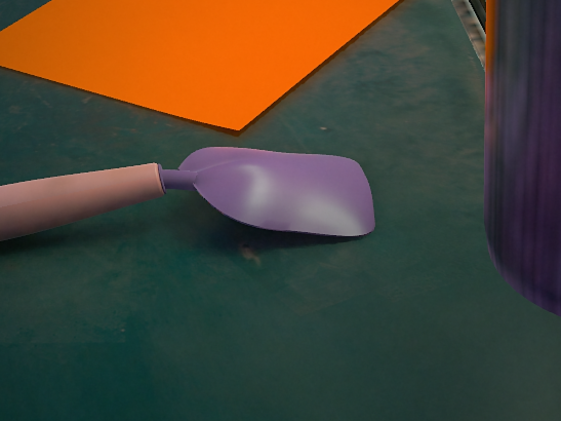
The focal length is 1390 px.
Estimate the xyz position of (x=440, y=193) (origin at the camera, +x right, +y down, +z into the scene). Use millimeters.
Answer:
(76, -8, 662)

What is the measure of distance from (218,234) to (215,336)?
0.244 ft

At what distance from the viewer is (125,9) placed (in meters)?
0.85

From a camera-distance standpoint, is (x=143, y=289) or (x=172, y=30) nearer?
(x=143, y=289)

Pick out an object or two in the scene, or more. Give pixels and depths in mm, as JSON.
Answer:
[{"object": "purple shovel", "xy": [249, 200], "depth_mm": 631}]

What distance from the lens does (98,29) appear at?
0.83m

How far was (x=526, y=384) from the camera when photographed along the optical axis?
1.794 feet

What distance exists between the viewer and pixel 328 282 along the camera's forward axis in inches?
24.05

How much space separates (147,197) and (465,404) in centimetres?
18.8

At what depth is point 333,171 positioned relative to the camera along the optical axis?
661 mm

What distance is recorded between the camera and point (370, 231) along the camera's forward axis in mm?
638

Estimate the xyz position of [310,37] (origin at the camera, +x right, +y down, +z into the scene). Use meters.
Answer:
(0.017, -0.100, 0.801)

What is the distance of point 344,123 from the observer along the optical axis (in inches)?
28.44

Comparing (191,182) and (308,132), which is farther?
(308,132)

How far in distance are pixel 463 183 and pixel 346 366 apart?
14.3cm

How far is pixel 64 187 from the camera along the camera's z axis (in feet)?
2.10

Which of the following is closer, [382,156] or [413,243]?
[413,243]

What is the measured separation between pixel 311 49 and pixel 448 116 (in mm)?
105
